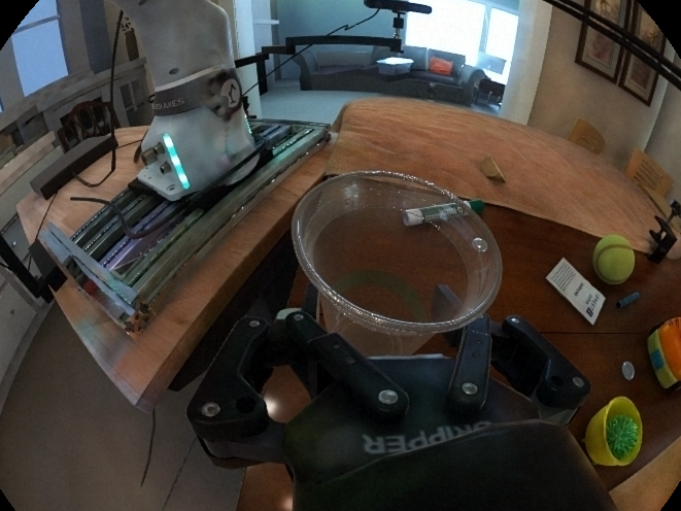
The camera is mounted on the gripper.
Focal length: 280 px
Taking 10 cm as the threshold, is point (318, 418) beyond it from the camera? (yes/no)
no
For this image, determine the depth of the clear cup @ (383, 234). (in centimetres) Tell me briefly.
Estimated at 16.8 cm.
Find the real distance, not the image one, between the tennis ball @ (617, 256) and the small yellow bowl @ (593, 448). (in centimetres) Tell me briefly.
~22.6 cm
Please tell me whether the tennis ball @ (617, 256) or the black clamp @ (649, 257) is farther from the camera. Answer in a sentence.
It's the black clamp.
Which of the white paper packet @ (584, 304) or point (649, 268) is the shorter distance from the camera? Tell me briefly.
The white paper packet @ (584, 304), I think.
